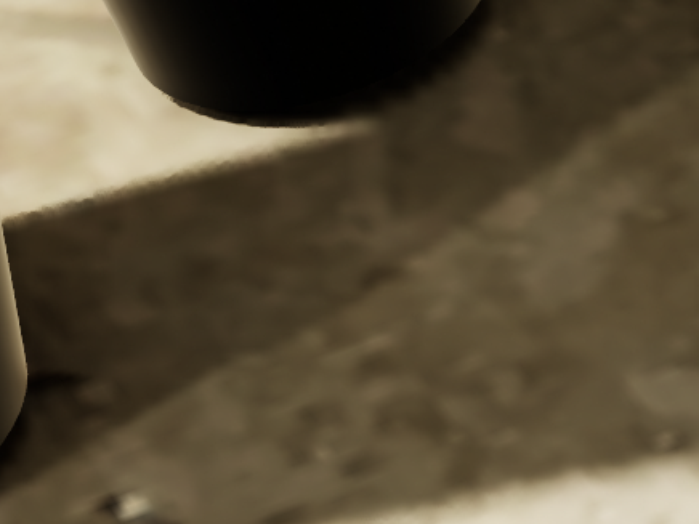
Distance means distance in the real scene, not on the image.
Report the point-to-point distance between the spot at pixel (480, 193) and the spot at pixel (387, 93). 5.8 centimetres
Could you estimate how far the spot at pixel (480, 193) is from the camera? 112.0 centimetres
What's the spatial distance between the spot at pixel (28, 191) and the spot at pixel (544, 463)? 20.2 centimetres
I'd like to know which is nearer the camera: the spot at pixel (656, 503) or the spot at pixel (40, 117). the spot at pixel (656, 503)
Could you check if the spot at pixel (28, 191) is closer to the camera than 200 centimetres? yes
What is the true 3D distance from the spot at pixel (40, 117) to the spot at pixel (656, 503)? 26.0 centimetres
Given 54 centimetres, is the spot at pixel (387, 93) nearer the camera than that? no
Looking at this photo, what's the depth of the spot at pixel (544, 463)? 102.9 centimetres
